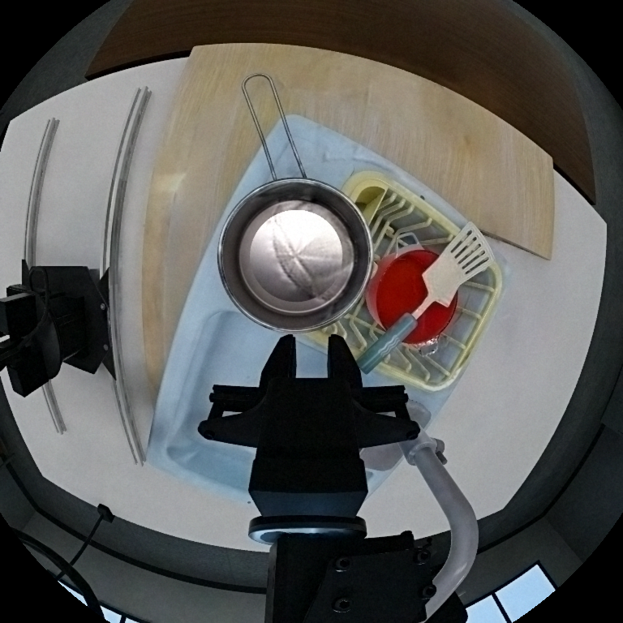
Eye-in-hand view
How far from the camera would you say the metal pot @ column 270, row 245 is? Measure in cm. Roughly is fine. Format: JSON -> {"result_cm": 18}
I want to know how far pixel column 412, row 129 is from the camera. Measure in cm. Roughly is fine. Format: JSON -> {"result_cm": 25}
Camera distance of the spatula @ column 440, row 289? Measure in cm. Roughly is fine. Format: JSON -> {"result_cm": 19}
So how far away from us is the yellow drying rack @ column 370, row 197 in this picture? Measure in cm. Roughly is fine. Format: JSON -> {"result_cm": 20}
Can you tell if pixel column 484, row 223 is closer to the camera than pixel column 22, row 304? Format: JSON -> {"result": false}
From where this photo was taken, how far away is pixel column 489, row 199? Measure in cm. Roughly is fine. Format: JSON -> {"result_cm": 27}
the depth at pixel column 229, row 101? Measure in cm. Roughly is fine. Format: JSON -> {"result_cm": 22}
